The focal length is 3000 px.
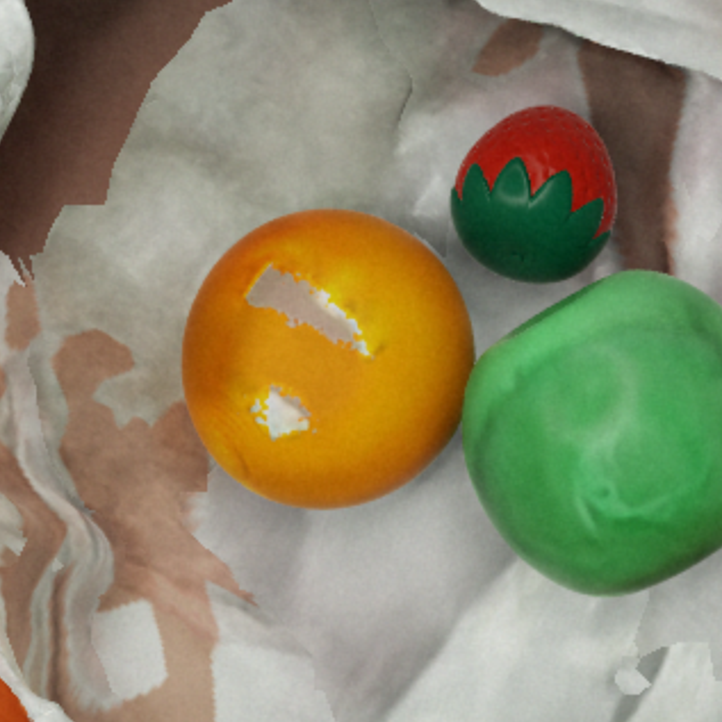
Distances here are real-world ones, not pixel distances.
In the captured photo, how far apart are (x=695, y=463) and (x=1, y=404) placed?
176 millimetres

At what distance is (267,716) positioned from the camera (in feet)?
2.509

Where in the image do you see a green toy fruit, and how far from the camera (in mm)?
(611,413), 688 mm

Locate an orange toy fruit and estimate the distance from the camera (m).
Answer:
[274,372], 0.711 m

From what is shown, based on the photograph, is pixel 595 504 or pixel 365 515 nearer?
pixel 595 504

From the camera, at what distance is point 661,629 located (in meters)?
0.760

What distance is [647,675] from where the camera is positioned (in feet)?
2.490

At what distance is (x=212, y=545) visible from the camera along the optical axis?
0.771 metres

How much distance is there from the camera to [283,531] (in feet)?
2.513

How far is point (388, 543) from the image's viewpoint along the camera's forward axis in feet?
2.508

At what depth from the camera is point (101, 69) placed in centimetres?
75.5

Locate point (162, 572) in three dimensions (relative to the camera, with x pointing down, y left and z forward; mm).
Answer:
(54, 51, 771)

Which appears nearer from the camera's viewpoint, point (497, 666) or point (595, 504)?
point (595, 504)

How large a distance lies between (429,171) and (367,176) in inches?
0.63

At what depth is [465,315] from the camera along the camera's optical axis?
730 mm

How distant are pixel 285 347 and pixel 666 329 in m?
0.090

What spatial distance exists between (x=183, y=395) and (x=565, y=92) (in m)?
0.126

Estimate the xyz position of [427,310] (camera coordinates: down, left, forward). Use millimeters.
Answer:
(-12, -16, 715)

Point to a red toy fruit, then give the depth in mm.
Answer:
[524,169], 730 mm
